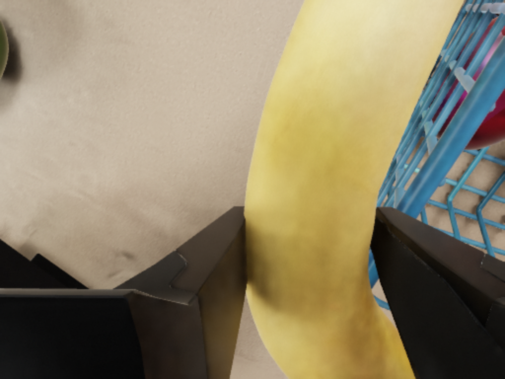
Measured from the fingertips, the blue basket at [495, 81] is 0.075 meters away.
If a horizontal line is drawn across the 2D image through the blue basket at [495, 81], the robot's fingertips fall below it.
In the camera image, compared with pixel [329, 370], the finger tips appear higher.
